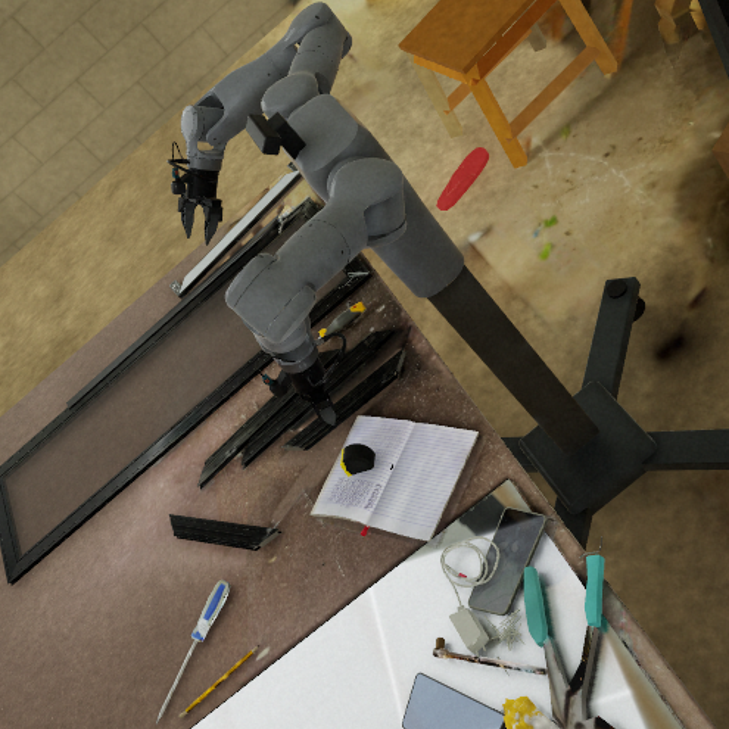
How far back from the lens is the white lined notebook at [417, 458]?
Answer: 6.3 feet
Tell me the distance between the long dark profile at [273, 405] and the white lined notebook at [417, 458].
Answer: 1.4 feet
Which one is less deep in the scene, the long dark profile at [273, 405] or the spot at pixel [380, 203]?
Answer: The spot at pixel [380, 203]
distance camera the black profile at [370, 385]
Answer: 6.9 feet
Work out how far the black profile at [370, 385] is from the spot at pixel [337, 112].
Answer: 1.7 feet
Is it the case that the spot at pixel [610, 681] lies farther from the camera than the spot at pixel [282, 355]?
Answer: No
